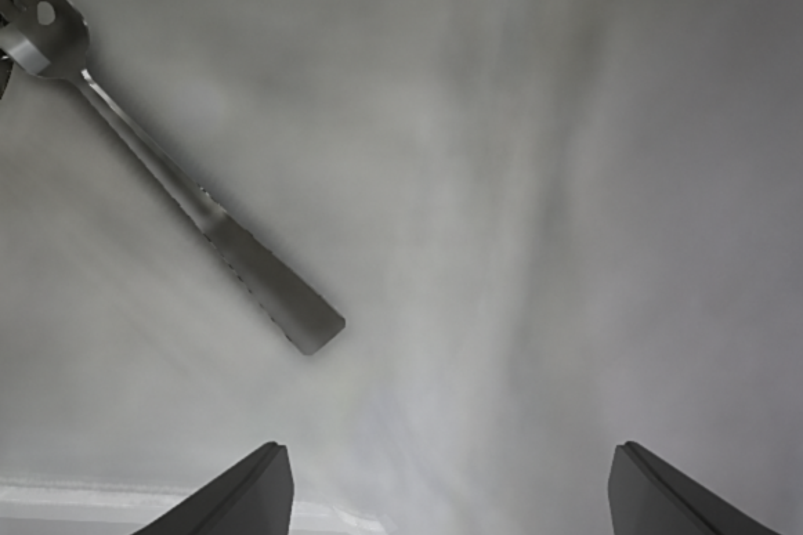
**how much do we shift the wrist sideways to center the fingers on the fork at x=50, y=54**
13.8 centimetres to the left.

**How far are the gripper fingertips from the surface at x=191, y=143?**
22.9 centimetres.

**Give the distance from the end effector fingertips to the surface at x=622, y=216.**
17.7 centimetres.

**In the direction the gripper is pointing, how far off is the fork?**
19.6 centimetres.

